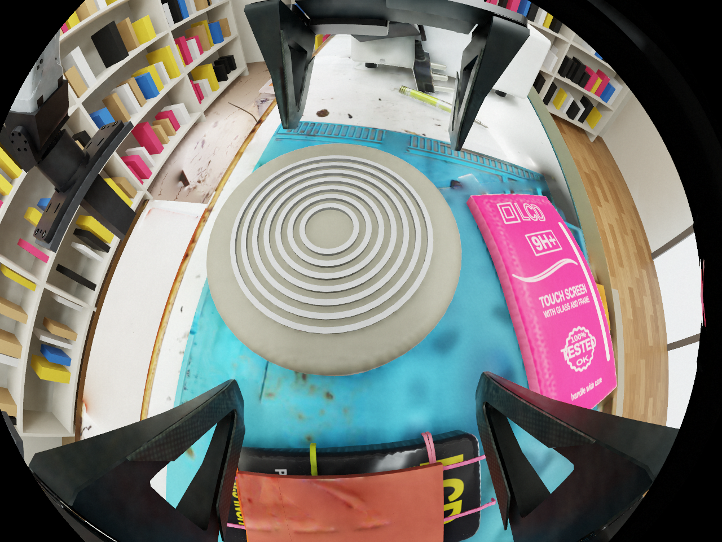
Operator: For this image, is the pink packet at pixel <544, 306> less than 7 cm away from the camera?
Robot: nope
Operator: Tell me which of the yellow-green screwdriver at pixel <444, 104> and point <374, 384> is more distant from the lens.
Robot: the yellow-green screwdriver at pixel <444, 104>
Operator: Could you work out the distance between the yellow-green screwdriver at pixel <444, 104> and the pink packet at pixel <544, 306>?
Robot: about 22.6 cm
Operator: What's the depth to point <135, 295>?
Robot: about 21.0 cm
Operator: closest to cam between point <204, 143> and point <467, 329>?
Robot: point <467, 329>
